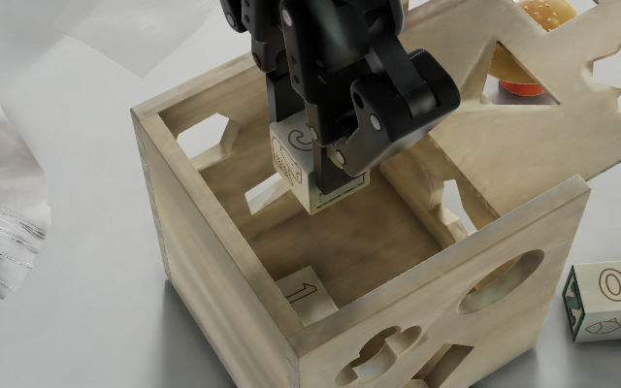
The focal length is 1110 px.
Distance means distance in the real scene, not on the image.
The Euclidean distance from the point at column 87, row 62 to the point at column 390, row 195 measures 209 mm.
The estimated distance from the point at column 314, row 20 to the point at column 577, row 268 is 258 mm.
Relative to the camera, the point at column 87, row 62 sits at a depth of 679 mm.
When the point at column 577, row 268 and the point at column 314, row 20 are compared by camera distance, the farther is the point at column 577, row 268.
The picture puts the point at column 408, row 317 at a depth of 441 mm.
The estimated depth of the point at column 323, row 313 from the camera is 538 mm.
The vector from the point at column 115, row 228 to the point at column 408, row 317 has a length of 225 mm.
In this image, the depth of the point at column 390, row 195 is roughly 613 mm.
